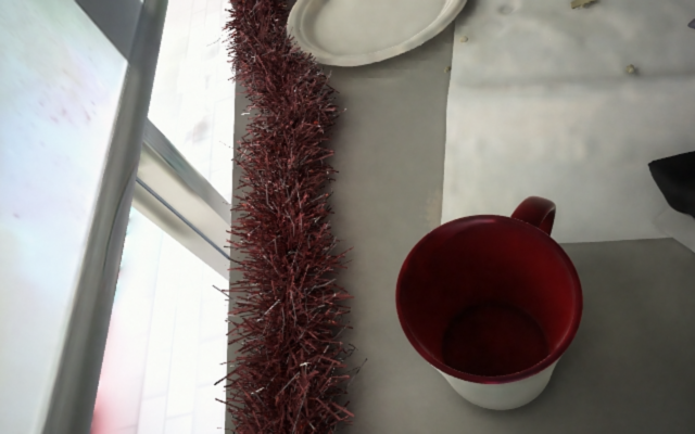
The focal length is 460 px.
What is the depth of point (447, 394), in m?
0.304
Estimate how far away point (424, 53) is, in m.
0.488
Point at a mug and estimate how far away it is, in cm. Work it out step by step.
Position in the image: (522, 292)
Edges: (462, 217), (523, 404)
Apparent span = sqrt((523 - 462)**2 + (404 - 217)**2) = 197 px
Actual span ~ 11.5 cm
Distance from the camera = focal length * actual span / apparent span = 460 * 11.5 / 197 = 26.9 cm
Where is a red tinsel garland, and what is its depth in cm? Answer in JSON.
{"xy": [283, 174], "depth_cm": 40.9}
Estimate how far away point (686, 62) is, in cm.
37.8
